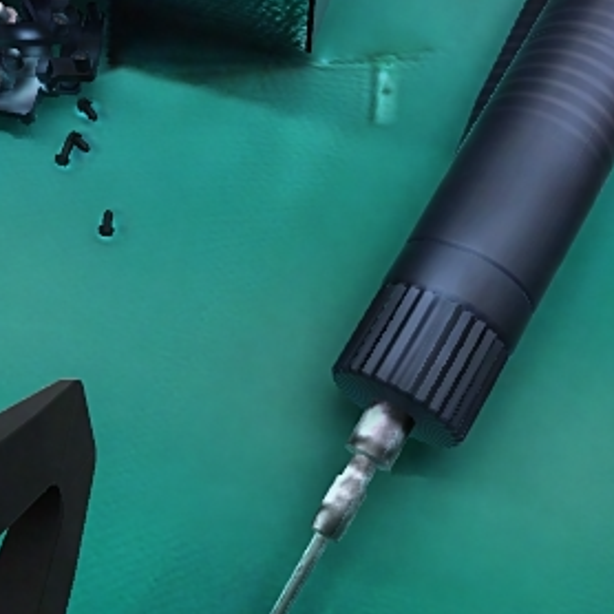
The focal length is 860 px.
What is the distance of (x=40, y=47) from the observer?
0.716 feet

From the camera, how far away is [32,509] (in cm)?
10.7

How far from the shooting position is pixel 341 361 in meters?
0.181

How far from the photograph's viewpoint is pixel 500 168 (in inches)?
7.27

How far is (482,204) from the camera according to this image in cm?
18.2

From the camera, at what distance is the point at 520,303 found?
0.179m

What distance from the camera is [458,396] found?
172 millimetres

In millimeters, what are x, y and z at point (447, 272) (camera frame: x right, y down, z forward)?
(29, -7, 177)

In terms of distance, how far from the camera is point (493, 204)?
0.181m

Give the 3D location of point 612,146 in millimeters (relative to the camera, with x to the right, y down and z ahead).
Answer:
(70, -36, 193)
